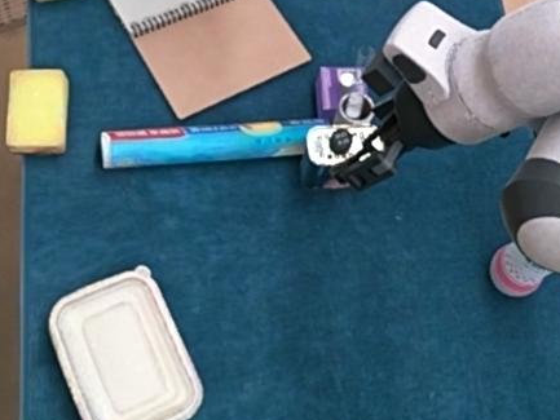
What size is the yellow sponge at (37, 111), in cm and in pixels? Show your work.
Actual span ≈ 11.4 cm
Opposite edges: (35, 154), (40, 69)
Span in pixels = sqrt((40 - 35)^2 + (154 - 69)^2) = 85 px
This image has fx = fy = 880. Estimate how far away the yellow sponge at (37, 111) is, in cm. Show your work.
Depth = focal length * actual span / span in pixels = 880 * 11.4 / 85 = 118.0 cm
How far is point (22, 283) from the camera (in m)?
1.052
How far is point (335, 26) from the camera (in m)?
1.311
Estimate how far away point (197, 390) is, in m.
0.980
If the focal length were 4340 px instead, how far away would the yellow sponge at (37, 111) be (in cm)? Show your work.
Depth = focal length * actual span / span in pixels = 4340 * 11.4 / 85 = 582.1 cm
